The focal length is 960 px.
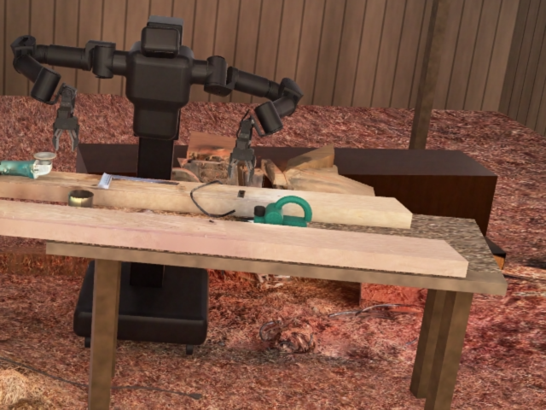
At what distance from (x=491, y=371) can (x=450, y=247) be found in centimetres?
114.4

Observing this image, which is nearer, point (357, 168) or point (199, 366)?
point (199, 366)

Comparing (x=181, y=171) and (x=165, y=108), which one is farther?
(x=181, y=171)

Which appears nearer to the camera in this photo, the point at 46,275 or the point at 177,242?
the point at 177,242

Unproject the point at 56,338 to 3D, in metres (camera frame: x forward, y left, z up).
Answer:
(4.256, 0.955, -0.590)

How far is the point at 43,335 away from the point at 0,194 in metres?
0.844

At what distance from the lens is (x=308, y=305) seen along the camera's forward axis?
4814 mm

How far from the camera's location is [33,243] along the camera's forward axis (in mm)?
5211

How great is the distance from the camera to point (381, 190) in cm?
544.8

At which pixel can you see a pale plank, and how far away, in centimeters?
(360, 249), 341.3 centimeters

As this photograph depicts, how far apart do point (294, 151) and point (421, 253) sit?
228.5 centimetres

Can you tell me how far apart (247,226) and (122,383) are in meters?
0.963

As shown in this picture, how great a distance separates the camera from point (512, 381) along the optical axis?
437.2 cm

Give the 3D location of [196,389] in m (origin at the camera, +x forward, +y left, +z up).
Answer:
(4.005, 0.317, -0.768)

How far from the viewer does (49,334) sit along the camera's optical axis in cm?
428.7

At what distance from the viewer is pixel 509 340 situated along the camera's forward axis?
15.537 feet

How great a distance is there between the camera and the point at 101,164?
16.547 feet

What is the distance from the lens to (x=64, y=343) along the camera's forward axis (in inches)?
166.03
